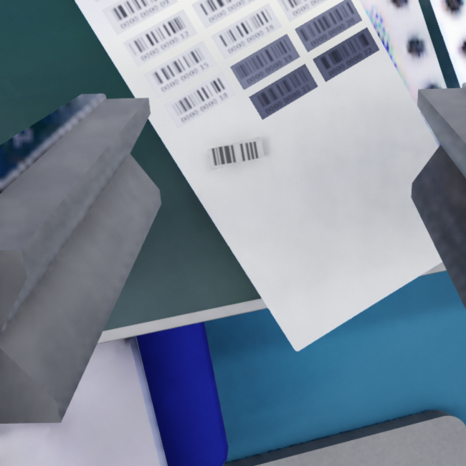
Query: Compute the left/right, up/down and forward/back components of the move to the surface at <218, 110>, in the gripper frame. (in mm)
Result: 21mm to the left; 17mm down; 98mm forward
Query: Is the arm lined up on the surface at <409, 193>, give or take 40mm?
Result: No
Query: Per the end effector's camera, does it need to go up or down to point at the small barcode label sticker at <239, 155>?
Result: Down
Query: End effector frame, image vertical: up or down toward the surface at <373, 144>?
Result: Down
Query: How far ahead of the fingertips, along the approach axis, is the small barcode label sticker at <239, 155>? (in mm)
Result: 90mm
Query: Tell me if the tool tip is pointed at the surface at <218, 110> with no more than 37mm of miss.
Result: Yes
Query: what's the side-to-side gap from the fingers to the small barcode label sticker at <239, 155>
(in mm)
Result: 14mm to the left
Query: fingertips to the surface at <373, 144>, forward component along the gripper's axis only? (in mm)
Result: 103mm
